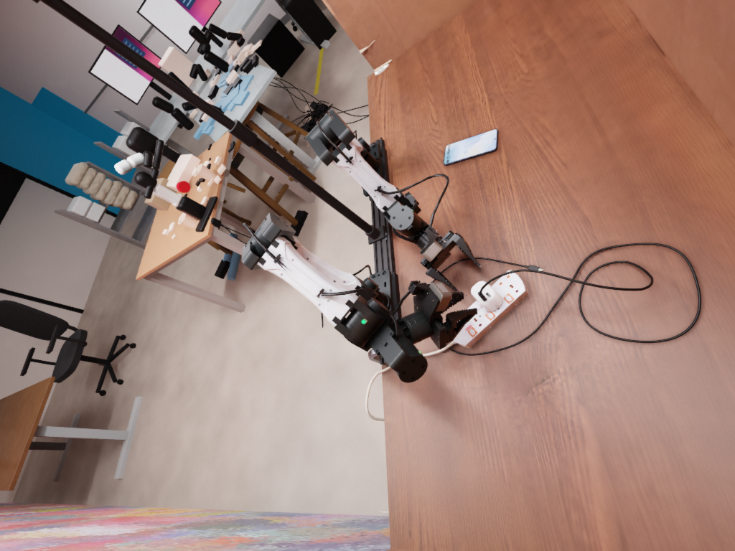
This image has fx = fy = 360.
A straight line from pixel 411,333 to the black charger cable @ 651,278 would be 429 mm long.
A straight line from the phone @ 485,147 to pixel 517,26 would be 446 mm long.
A straight line from pixel 406,3 to pixel 314,261 would be 1093 mm long.
A straight line from pixel 644,124 to pixel 468,269 would be 479 mm long.
From the camera's viewpoint, the closer of pixel 468,269 and the black charger cable @ 651,278 is the black charger cable @ 651,278.
